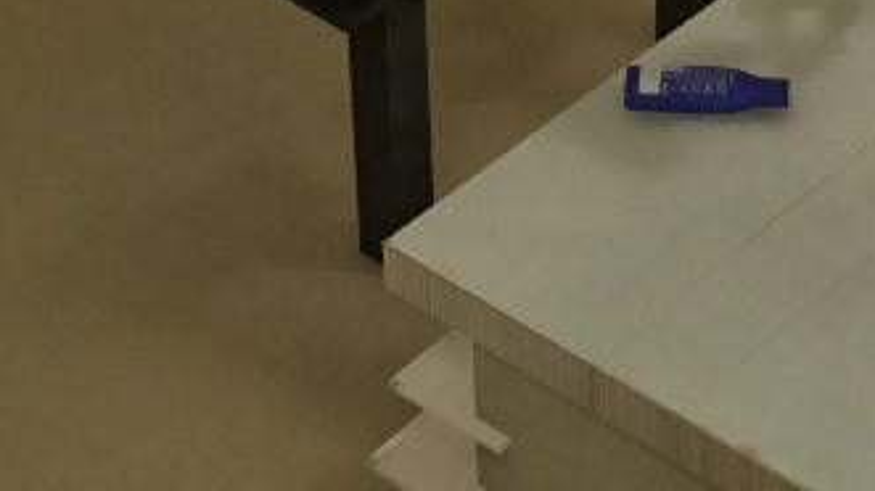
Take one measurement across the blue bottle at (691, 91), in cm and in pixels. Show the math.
True size ≈ 15.7 cm
Edges: (623, 91), (790, 91)
Size in pixels = 790 - 623 = 167 px
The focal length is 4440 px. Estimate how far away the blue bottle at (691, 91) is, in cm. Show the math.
Depth = focal length × true size / size in pixels = 4440 × 15.7 / 167 = 417.4 cm
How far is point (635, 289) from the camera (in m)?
4.01
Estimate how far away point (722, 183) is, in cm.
413.3
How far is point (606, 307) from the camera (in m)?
3.99
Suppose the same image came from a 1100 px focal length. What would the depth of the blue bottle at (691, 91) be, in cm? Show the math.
Depth = focal length × true size / size in pixels = 1100 × 15.7 / 167 = 103.4 cm
